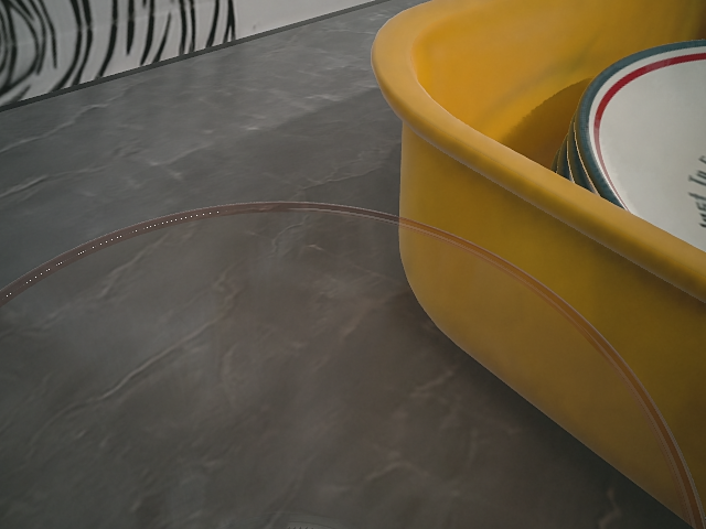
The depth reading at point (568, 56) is 21.8 centimeters.
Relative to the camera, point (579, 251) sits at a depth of 10.9 centimeters.
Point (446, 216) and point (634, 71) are 12.3 centimeters apart.
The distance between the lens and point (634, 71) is 21.1 centimeters.
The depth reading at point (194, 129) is 24.7 centimeters.
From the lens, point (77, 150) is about 23.0 centimeters away.
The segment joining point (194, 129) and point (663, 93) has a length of 17.4 centimeters.
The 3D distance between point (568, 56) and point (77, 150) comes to 18.1 centimeters.
